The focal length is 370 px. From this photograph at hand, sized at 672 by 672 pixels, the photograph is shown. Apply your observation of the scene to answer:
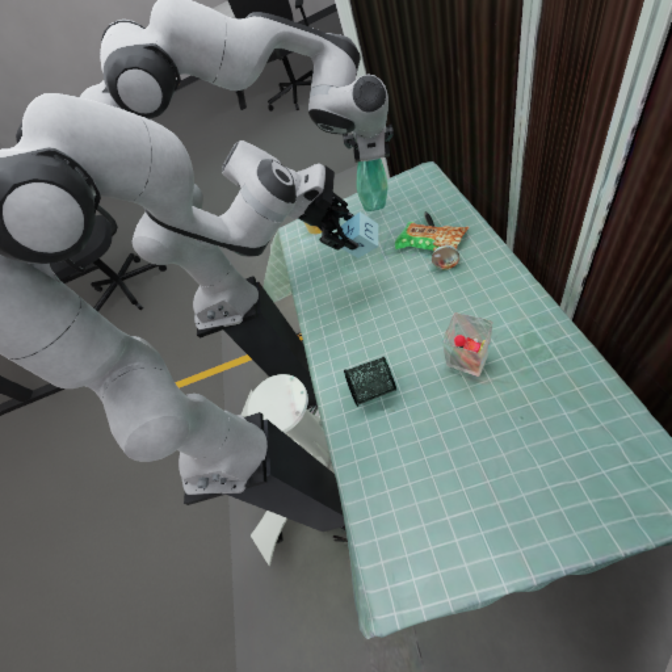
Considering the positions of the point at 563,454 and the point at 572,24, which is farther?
the point at 572,24

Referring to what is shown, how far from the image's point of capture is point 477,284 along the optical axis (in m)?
0.956

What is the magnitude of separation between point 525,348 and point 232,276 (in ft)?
2.587

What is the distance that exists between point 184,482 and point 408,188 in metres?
1.105

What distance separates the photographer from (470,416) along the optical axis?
779 mm

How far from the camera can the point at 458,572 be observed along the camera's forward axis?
64.1cm

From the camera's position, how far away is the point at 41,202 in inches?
13.95

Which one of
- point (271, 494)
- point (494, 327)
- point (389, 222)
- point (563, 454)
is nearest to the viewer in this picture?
point (563, 454)

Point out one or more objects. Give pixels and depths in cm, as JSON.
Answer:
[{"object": "blue numbered cube", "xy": [353, 231], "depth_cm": 89.1}, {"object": "clear plastic box", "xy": [454, 361], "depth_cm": 81.7}, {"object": "green bottle", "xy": [366, 187], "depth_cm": 111.6}, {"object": "black mesh pen holder", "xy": [362, 398], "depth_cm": 81.9}]

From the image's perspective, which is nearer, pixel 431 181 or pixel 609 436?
pixel 609 436

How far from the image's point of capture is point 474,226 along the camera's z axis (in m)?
1.069

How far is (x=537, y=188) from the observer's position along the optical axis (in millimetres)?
1200

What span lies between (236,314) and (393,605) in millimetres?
832

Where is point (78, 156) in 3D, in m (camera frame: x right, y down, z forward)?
(-0.288, -0.200, 0.415)

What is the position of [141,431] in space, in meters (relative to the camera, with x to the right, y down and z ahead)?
(-0.278, 0.136, 0.531)

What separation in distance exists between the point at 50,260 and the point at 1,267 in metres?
0.069

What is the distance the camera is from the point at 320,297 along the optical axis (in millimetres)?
1104

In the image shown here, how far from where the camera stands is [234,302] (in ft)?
3.619
